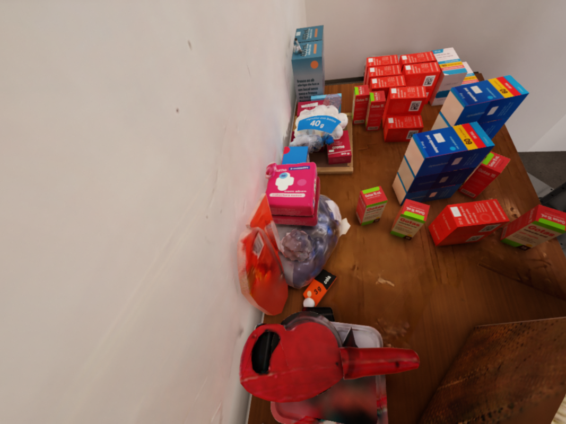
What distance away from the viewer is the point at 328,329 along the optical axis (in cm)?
30.0

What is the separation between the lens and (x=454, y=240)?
1.371 feet

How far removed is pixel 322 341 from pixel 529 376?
0.678ft

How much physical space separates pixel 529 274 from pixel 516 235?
71 millimetres

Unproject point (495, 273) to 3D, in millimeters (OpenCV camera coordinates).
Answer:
(379, 109, 403)

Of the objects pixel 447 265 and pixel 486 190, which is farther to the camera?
pixel 486 190

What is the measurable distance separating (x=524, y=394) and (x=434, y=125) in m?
0.469

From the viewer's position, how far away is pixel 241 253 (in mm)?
298

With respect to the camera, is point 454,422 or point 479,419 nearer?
point 479,419

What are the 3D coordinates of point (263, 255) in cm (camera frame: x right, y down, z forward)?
(-2.6, 6.4, 34.0)

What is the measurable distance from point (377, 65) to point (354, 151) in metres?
0.237

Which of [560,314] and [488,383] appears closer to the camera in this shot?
[488,383]

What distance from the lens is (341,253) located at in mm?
470

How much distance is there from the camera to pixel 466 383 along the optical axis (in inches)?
11.73

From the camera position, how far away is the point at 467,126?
0.378 meters

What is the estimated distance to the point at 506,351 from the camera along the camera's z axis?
0.275m

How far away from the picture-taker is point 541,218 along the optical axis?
350 millimetres
